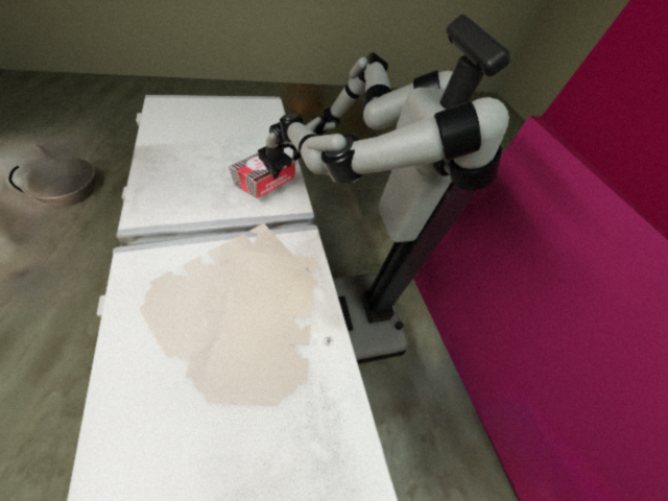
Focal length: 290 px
Query: depth of the irregular beige sheet at column 275, row 289
No need to be exact.
Result: It's 0.9 m away.
Query: From the camera, how far is the spot at pixel column 431, row 348? No need to be exact.
Result: Looks like 1.7 m.
Query: In the actual world, the spot at pixel column 34, row 263 is how far from the spot at pixel column 198, row 117? No need to be exact.
Result: They're about 1.4 m apart.
Query: Can you tell how much farther the camera is from the spot at pixel column 478, row 332 than from the spot at pixel column 269, row 291? No need to be exact.
Result: Around 0.6 m deeper.
